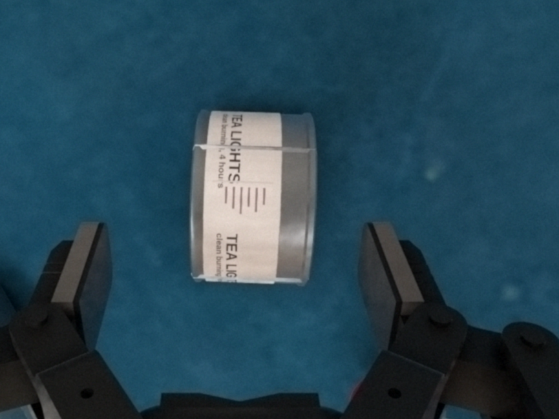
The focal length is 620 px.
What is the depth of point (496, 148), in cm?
23.5
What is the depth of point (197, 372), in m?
0.266
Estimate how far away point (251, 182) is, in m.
0.183
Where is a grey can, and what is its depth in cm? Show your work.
Location: (295, 125)
Endpoints: (195, 128), (315, 132)
Size in the image = sqrt((315 - 195)^2 + (132 - 128)^2) = 120 px
True size: about 3.7 cm
Distance from the camera = focal length * true size / size in the image = 620 * 3.7 / 120 = 19.1 cm
